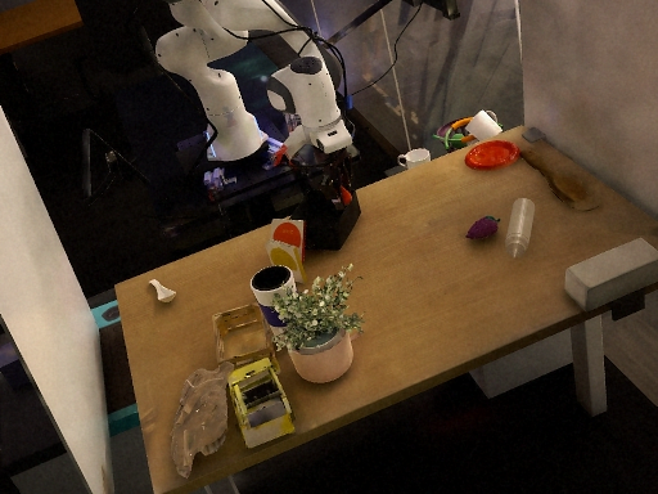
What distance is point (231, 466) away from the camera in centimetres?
150.0

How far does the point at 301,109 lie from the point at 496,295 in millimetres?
567

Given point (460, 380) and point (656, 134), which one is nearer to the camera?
point (656, 134)

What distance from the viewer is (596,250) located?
1736mm

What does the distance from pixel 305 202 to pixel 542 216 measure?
59.0cm

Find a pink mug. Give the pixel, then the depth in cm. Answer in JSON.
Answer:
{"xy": [318, 364], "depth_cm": 156.6}

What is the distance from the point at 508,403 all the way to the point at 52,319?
138.2 centimetres

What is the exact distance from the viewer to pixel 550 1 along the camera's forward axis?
1919 millimetres

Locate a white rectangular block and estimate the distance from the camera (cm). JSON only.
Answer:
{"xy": [587, 290], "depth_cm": 156.3}

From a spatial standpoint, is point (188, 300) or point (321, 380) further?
point (188, 300)

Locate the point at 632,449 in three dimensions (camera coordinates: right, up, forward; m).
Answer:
(0.812, -0.541, 2.181)

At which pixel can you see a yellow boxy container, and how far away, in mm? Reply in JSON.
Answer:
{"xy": [269, 412], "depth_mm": 1455}

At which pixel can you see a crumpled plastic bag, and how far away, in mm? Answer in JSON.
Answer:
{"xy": [210, 414], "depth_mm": 1509}

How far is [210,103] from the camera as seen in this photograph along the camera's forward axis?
226.7cm

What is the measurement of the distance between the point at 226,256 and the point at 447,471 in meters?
0.864

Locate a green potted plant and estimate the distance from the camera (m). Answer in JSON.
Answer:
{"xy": [314, 326], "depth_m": 1.558}

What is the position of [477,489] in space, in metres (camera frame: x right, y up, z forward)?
(0.399, -0.652, 2.197)

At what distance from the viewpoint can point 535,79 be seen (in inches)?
82.91

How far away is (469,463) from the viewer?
2.271 meters

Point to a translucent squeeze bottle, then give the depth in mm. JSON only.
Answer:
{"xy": [522, 224], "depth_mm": 1789}

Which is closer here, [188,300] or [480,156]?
[188,300]

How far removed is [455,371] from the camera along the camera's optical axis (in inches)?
61.62

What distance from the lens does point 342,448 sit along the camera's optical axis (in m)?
2.425
